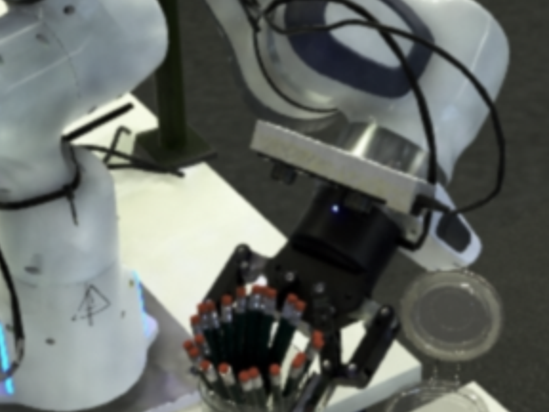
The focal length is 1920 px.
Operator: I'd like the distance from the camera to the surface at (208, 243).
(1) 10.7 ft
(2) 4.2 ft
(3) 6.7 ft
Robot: (3)
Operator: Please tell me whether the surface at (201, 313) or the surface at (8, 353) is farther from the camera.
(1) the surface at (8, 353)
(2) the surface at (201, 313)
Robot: (1)
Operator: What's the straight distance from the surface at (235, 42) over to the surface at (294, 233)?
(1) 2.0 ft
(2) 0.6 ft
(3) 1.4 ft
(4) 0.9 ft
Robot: (2)
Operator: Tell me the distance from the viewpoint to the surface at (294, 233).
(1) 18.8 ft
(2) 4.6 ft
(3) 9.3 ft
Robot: (2)
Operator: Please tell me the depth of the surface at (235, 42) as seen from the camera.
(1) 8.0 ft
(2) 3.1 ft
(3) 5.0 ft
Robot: (3)
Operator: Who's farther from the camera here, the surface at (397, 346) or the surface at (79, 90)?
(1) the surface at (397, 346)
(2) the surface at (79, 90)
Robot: (1)
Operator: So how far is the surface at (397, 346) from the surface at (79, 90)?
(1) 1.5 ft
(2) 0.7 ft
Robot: (1)
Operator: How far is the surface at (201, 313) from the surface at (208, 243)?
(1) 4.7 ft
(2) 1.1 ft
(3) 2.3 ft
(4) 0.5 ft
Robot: (3)
